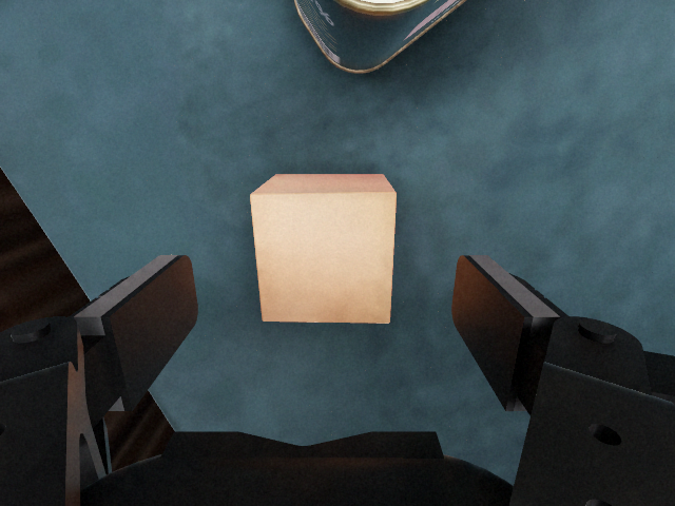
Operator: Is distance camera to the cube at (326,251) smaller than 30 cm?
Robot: Yes.
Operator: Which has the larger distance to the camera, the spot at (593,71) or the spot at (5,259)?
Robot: The spot at (5,259).
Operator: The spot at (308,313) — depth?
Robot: 13.6 cm.
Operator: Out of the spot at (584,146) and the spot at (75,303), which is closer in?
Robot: The spot at (584,146).
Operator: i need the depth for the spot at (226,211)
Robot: 17.3 cm.
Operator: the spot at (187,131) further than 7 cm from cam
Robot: Yes.
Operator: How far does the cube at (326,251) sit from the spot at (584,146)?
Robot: 13.2 cm.
